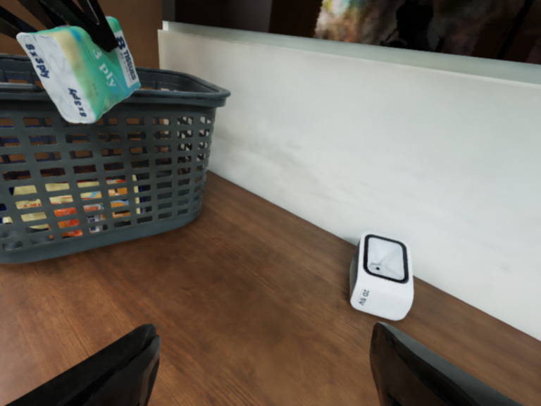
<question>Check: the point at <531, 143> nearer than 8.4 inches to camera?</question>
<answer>No.</answer>
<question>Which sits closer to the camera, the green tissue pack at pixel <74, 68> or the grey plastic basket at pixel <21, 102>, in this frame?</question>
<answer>The green tissue pack, I think.</answer>
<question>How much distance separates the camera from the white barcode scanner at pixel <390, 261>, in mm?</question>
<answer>Roughly 469 millimetres from the viewpoint.</answer>
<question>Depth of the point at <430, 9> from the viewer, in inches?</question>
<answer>I'd say 16.5 inches.</answer>
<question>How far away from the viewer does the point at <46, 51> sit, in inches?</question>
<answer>Looks like 5.9 inches.</answer>
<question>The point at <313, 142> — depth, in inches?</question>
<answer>It's 22.7 inches away.</answer>
